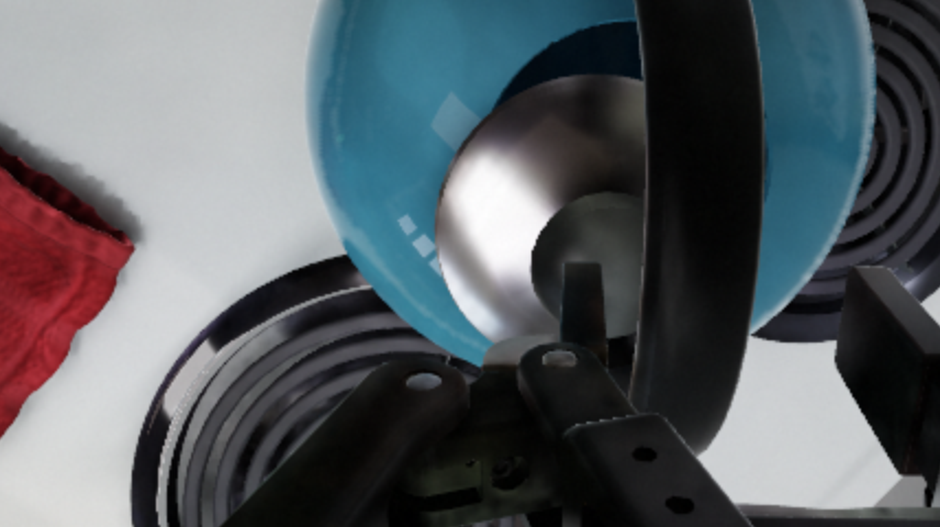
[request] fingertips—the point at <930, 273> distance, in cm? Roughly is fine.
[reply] The fingertips are 29 centimeters from the point at <930, 273>.
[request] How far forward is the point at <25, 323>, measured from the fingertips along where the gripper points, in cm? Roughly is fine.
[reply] About 15 centimeters, forward only.
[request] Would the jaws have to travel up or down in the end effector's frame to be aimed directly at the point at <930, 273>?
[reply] In the gripper's frame, the vertical direction toward the point at <930, 273> is down.
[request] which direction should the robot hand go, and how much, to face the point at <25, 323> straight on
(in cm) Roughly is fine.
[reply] The move is 24 centimeters to the left and 8 centimeters down.
